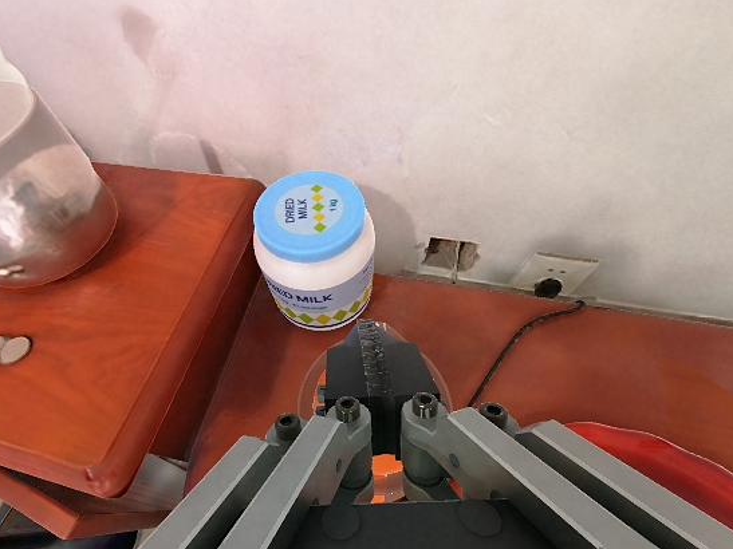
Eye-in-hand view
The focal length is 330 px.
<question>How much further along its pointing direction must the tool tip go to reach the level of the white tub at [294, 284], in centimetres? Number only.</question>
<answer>20.0</answer>
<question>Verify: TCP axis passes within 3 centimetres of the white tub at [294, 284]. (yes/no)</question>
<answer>no</answer>
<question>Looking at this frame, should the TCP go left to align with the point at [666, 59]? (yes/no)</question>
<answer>no</answer>
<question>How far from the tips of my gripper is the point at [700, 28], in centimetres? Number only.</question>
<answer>36.3</answer>
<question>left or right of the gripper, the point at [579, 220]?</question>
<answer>right</answer>
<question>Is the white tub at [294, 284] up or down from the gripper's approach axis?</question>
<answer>down</answer>
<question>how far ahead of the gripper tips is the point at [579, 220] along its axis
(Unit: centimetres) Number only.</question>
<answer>30.0</answer>
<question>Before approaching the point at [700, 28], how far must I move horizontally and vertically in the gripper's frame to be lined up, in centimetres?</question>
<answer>right 26.5, up 17.1</answer>
